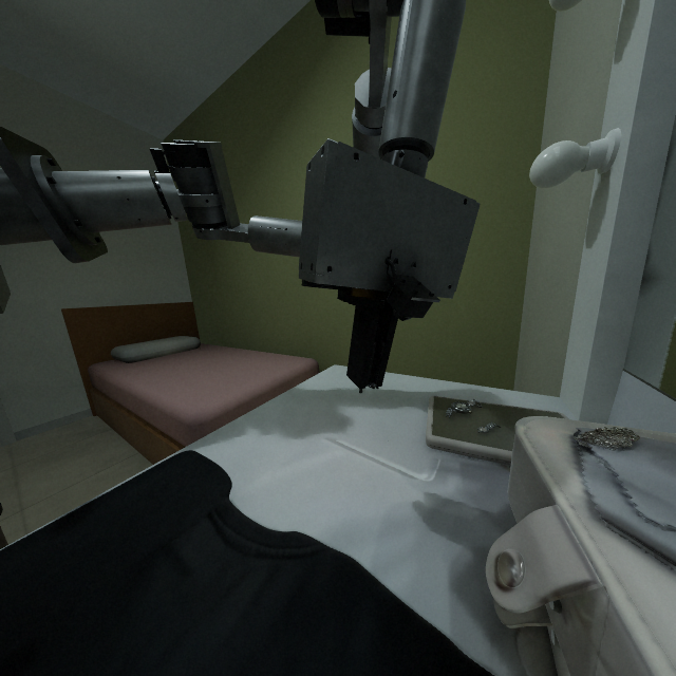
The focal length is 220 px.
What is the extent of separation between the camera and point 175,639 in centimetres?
13.9

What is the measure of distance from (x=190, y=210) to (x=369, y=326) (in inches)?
16.90

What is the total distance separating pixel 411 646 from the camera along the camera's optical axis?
131 millimetres

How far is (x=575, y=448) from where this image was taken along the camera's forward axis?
0.411 feet

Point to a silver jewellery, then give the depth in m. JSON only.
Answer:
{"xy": [607, 440], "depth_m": 0.115}

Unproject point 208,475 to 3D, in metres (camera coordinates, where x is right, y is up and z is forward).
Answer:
(-0.158, -0.169, 0.268)

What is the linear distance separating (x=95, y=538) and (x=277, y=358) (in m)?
1.647

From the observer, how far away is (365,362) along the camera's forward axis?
7.87 inches

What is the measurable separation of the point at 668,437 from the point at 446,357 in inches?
50.28

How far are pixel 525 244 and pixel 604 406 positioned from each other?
1.035 metres

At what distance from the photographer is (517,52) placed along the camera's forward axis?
93.6 cm

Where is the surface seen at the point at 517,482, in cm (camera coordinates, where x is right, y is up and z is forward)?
(11.5, -9.2, 14.0)

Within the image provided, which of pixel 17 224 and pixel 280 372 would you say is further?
pixel 280 372

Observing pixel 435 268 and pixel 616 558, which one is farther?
pixel 435 268

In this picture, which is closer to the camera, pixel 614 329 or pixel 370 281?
pixel 370 281

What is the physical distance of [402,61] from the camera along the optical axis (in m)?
0.144

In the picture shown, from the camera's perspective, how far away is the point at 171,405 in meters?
1.119

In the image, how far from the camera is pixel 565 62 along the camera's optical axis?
71.2 cm
